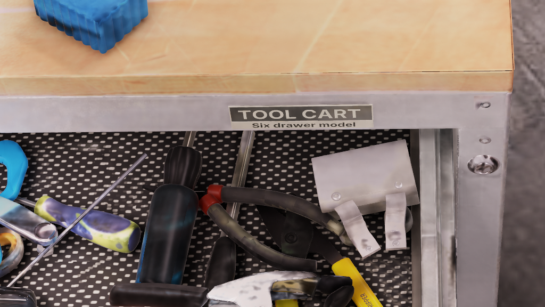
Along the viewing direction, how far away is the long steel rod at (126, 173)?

110.6 cm

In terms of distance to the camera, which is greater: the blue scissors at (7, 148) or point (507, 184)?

point (507, 184)

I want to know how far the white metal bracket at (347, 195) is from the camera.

107.7 cm

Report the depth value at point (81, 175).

114.8 cm

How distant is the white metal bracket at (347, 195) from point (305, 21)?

11.7 cm

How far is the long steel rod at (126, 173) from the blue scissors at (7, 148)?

9.8 cm

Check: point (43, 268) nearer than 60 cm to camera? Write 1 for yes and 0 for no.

0

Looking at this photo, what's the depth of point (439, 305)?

102.4 cm

